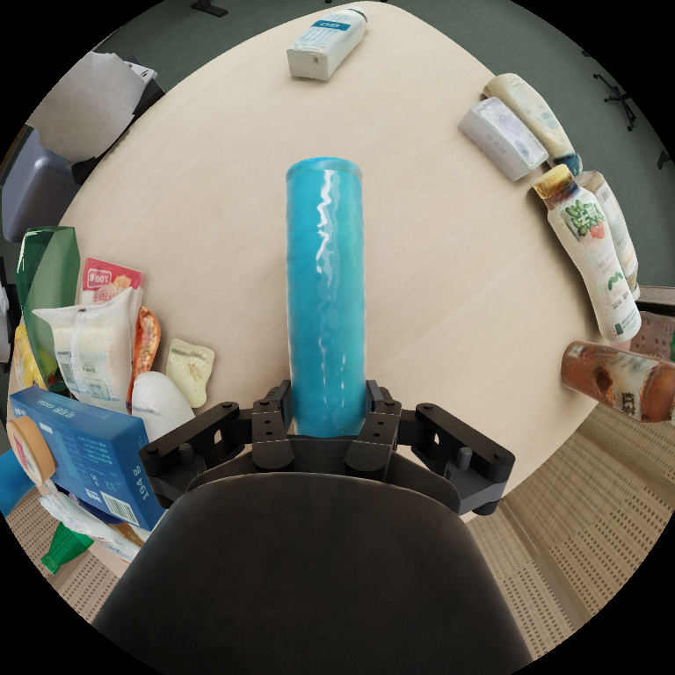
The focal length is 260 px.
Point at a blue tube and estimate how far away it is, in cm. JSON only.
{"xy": [328, 265], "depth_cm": 12.4}
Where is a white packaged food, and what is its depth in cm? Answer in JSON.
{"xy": [99, 362], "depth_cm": 17.6}
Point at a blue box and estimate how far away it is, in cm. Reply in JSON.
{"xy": [111, 466], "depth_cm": 13.3}
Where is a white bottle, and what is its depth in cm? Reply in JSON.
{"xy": [602, 263], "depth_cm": 15.6}
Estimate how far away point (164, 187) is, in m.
0.20
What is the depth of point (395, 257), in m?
0.21
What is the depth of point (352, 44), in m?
0.16
